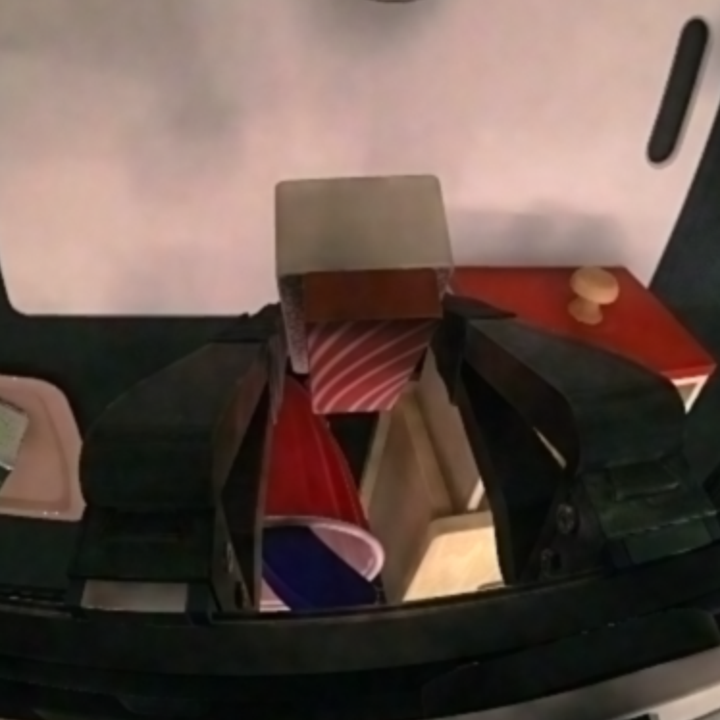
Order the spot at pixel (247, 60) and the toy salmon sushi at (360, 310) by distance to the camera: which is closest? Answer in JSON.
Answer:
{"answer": "toy salmon sushi at (360, 310)"}
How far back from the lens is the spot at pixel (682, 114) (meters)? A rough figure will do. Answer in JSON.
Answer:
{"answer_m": 0.25}
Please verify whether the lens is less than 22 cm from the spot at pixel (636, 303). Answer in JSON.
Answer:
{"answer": false}
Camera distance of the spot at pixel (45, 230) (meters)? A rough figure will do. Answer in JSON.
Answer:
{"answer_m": 0.23}
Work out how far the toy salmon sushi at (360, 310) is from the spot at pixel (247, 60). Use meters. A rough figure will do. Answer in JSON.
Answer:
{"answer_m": 0.15}
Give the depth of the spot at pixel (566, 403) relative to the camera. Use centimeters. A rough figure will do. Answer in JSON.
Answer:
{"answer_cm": 8}
